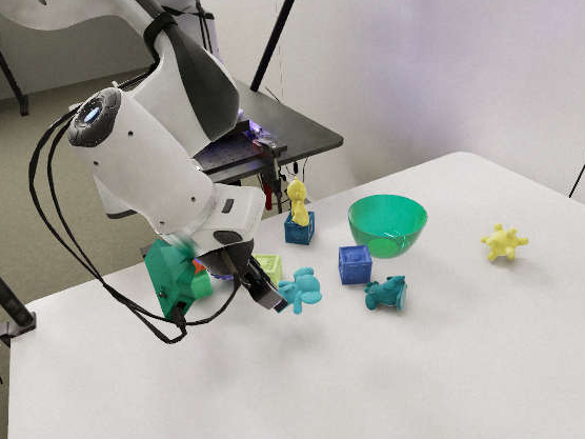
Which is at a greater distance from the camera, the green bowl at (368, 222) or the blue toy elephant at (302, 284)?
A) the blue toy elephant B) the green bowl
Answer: B)
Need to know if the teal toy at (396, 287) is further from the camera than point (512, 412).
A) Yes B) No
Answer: A)
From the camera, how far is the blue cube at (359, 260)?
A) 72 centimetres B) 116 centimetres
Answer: A)
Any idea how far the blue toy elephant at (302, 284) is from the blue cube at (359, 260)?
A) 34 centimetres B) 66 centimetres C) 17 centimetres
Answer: C)
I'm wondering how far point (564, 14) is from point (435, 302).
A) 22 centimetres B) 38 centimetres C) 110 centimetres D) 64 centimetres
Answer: D)
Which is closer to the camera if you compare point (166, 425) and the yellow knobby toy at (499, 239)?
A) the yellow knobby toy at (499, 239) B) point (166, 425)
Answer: B)
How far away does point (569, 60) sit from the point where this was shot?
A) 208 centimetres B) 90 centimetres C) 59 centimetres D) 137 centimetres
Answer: B)
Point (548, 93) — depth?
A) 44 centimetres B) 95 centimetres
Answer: B)
